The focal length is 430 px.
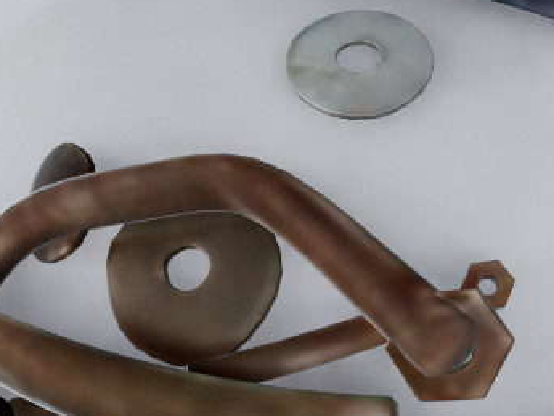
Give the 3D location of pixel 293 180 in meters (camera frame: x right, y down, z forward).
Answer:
(0.002, -0.004, 0.059)

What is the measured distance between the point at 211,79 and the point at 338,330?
0.175 ft

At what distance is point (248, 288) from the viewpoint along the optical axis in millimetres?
59

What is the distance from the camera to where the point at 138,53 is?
9.0 centimetres

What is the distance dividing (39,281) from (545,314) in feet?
0.267

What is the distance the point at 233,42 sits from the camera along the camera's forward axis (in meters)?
0.086

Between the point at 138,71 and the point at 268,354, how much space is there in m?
0.064

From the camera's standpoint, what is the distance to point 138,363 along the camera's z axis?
43mm

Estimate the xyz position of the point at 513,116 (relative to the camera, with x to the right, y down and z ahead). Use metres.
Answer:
(0.041, -0.016, 0.066)

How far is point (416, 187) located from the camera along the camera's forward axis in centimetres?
6.4

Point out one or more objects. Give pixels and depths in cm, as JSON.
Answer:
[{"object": "large rusty bolt", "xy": [159, 405], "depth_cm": 3.8}, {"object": "flat washer", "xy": [370, 93], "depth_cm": 7.0}]

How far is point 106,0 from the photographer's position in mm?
103

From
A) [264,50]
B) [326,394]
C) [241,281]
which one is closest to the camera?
[326,394]

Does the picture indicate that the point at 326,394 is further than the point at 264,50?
No

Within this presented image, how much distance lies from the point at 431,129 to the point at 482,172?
0.012 meters

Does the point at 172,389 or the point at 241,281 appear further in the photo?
the point at 241,281

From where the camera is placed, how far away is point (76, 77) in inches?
3.57

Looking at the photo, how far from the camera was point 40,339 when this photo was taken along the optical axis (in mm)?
46
